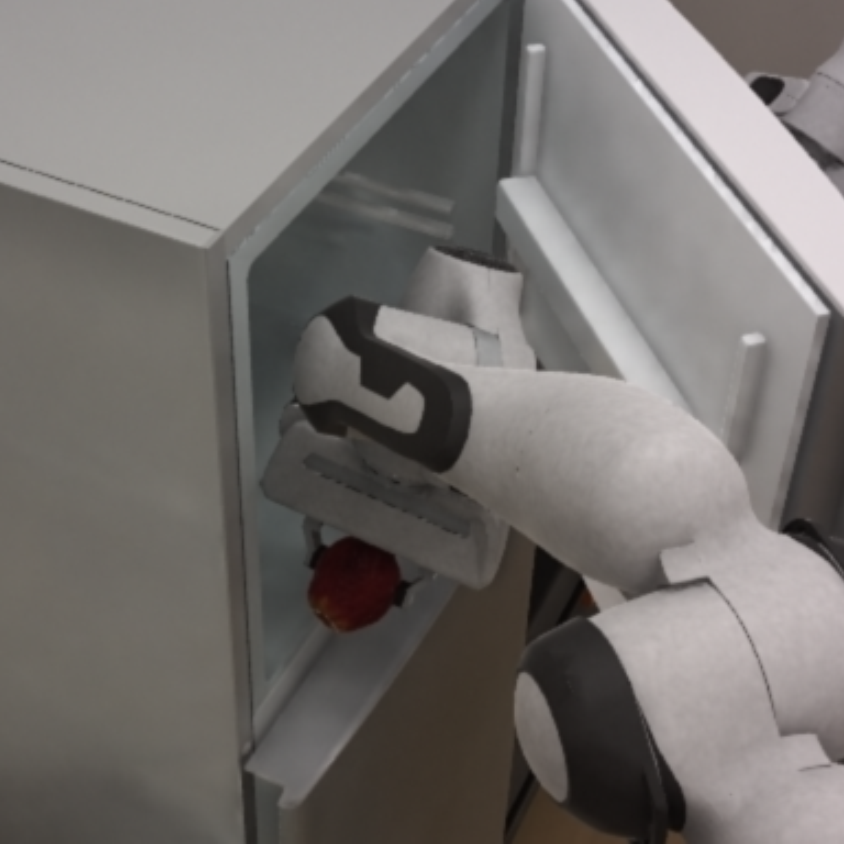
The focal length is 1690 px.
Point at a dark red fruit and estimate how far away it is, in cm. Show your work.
Pixel: (354, 598)
Edges: (334, 630), (372, 545)
Size in pixels = √((372 − 334)² + (630 − 545)²) = 93 px
Real size ≈ 7.5 cm
Depth = focal length × real size ÷ size in pixels = 1690 × 7.5 ÷ 93 = 136.3 cm
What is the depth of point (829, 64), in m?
1.33
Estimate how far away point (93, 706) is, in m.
1.43
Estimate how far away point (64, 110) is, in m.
1.15
